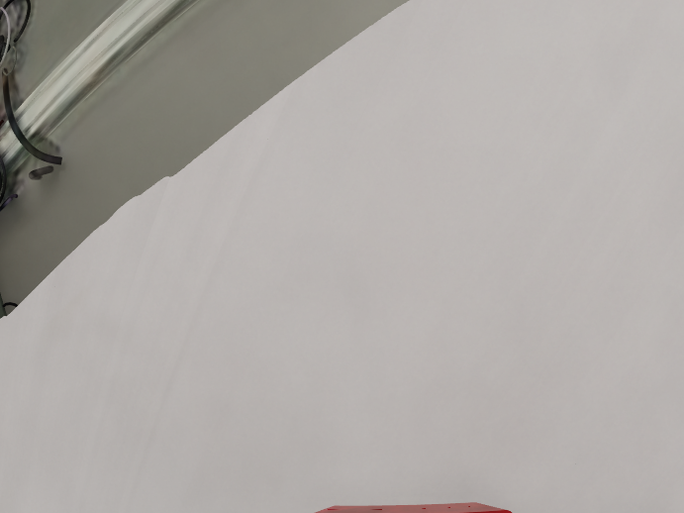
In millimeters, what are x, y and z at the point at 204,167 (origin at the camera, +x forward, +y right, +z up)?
(180, -45, 29)

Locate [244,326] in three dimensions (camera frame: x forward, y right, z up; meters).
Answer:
(0.172, -0.030, -0.021)

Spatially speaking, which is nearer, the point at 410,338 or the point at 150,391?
the point at 410,338

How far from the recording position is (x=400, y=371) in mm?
156

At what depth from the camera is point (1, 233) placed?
1028 mm

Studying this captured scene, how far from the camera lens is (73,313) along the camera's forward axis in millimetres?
197

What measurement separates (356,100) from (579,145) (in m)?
0.07

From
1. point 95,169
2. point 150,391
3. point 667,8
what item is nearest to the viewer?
point 667,8

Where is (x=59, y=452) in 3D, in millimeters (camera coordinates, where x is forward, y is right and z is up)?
(198, -113, -76)

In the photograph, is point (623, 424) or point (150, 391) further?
point (150, 391)

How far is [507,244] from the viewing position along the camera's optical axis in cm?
14.8

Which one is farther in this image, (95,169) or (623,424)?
(95,169)

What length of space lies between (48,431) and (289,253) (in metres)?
0.13

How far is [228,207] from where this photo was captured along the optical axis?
0.578ft

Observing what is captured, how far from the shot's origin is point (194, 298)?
0.18m

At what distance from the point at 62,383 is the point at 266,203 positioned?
0.11 metres

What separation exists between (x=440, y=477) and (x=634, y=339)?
6.6 cm

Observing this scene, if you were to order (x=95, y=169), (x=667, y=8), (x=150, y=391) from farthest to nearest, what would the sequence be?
(x=95, y=169), (x=150, y=391), (x=667, y=8)

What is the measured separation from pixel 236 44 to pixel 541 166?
81.2 centimetres

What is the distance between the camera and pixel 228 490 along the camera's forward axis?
6.78 inches

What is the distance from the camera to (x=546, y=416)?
0.14 m

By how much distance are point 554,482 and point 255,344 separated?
0.10 metres

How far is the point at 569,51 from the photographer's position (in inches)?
5.67
